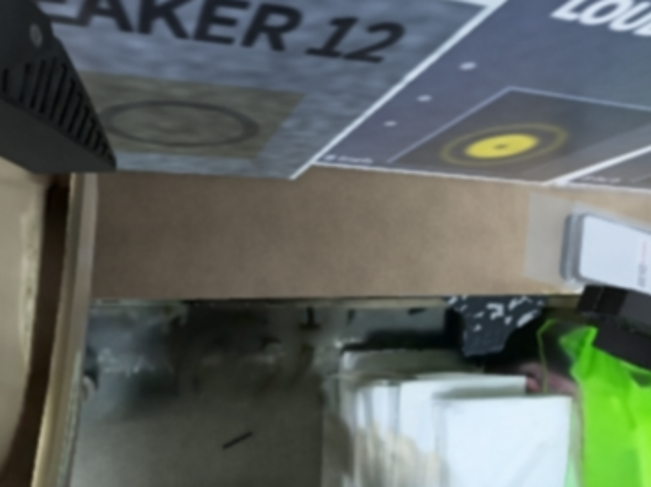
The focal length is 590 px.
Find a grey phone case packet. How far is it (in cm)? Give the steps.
Location: (549, 212)
Endpoints: (552, 283), (559, 197)
Size in pixels = √((559 − 552)² + (283 − 197)²) = 86 px
True size ≈ 10.1 cm
Depth = focal length × true size / size in pixels = 590 × 10.1 / 86 = 69.3 cm
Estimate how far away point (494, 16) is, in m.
0.318
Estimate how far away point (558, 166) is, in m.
0.607
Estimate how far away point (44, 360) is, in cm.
43.2
